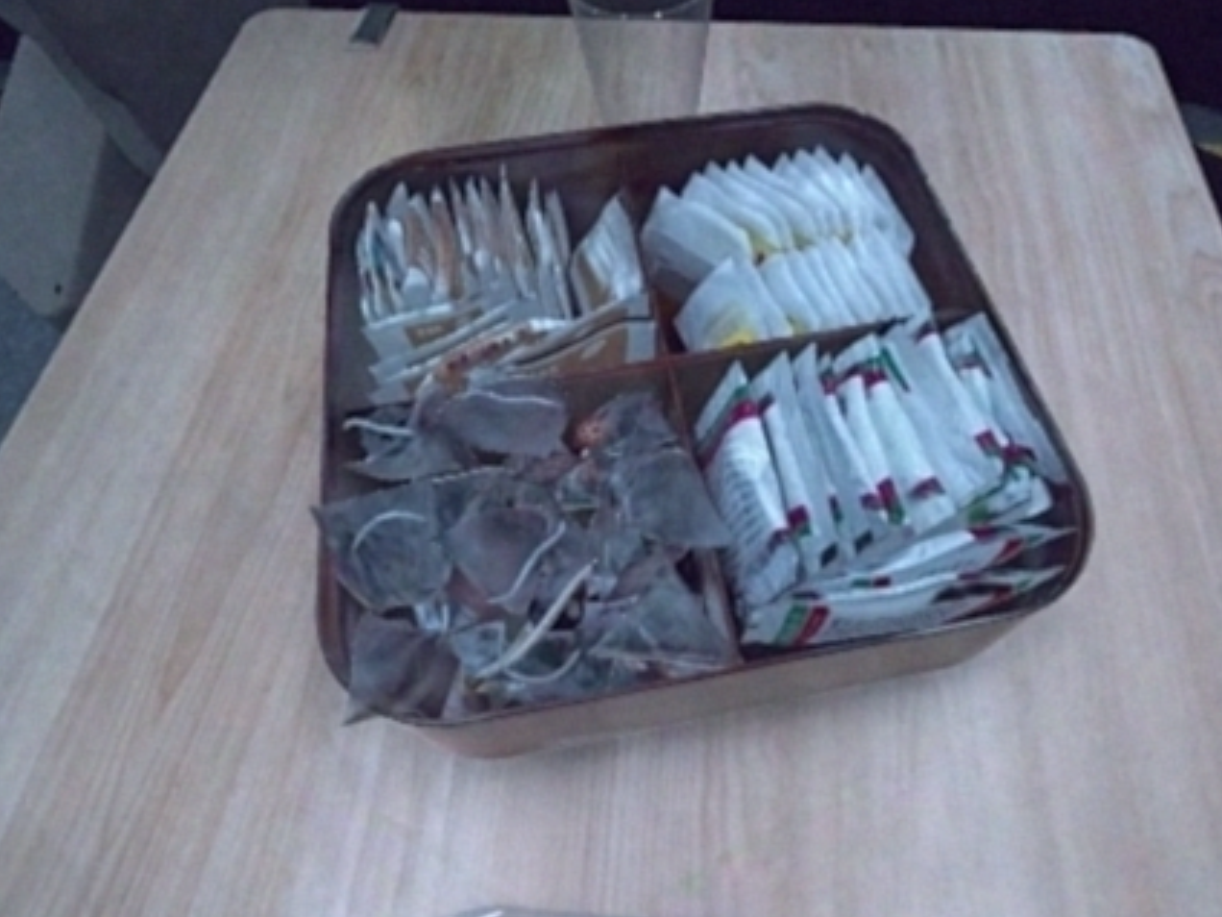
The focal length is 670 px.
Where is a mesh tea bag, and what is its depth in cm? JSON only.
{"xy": [531, 405], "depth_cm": 24.0}
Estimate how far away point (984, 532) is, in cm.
20.9
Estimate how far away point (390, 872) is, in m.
0.24
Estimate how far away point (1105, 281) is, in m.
0.35
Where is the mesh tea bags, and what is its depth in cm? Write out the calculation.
Position in the image: (488, 537)
Endpoints: (487, 510), (533, 591)
Size in pixels = √((533 − 487)² + (591 − 510)²) = 93 px
True size ≈ 3.2 cm
Distance from the camera = focal length × true size / size in pixels = 670 × 3.2 / 93 = 23.1 cm
